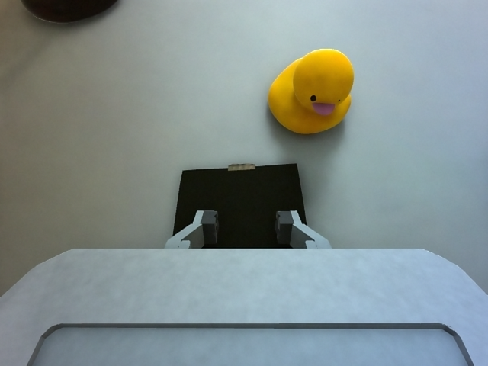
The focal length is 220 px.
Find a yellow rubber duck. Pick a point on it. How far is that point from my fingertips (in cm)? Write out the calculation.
Where the fingertips would meet: pixel (246, 217), depth ≈ 16.3 cm
Yellow rubber duck: pixel (295, 100), depth ≈ 17.2 cm
Forward = object depth − fingertip depth = 17.2 − 16.3 = 0.9 cm
Right of the fingertips ≈ 3.9 cm
Down from the fingertips ≈ -9.2 cm
Straight-line distance = √(forward² + right² + down²) = √(0.9² + 3.9² + (-9.2)²) = 10.0 cm
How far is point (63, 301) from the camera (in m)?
0.085
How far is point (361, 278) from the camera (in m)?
0.095
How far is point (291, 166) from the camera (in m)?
0.180
